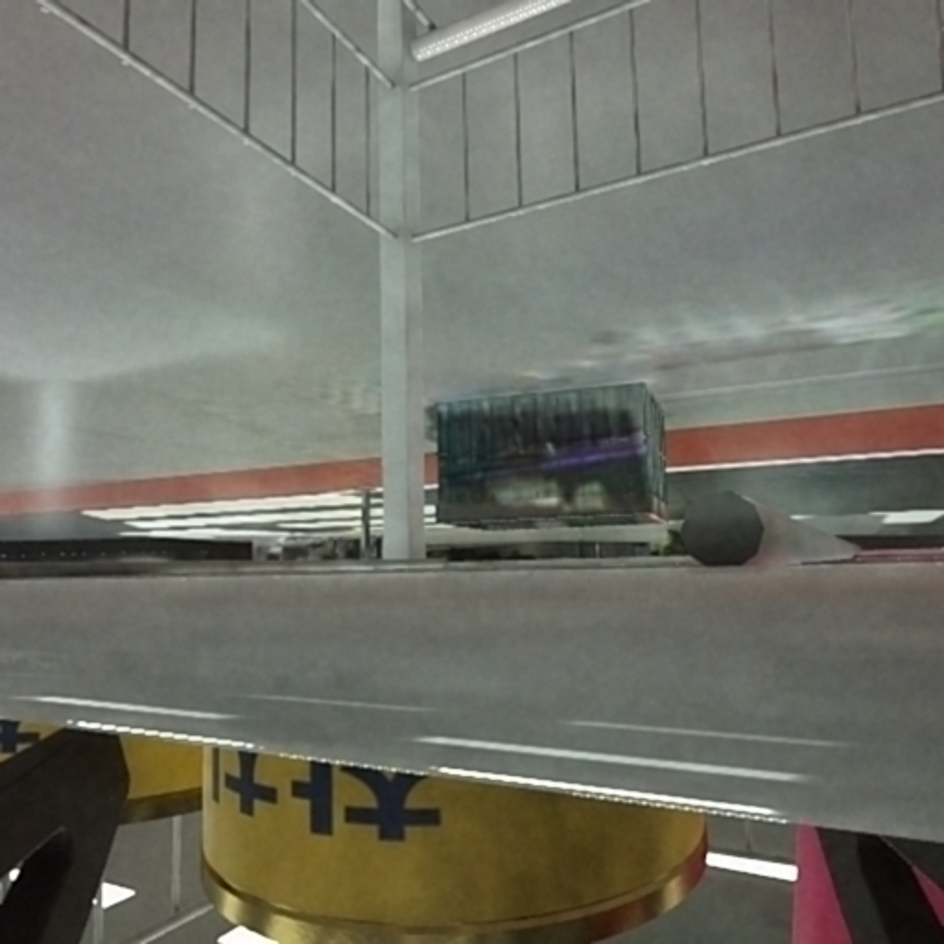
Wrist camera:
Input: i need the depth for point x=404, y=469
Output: 33.7 centimetres or so.
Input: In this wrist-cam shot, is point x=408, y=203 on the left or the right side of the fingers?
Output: Looks like left.
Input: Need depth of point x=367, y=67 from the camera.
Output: It's about 34.4 centimetres away.
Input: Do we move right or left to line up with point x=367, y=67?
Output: Should be left.
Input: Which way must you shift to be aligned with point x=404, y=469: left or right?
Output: Going by the photo, left.
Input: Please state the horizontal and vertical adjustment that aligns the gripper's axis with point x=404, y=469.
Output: You'd move 3.0 centimetres left and 5.9 centimetres down.
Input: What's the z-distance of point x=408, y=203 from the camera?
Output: Approximately 35.3 centimetres.
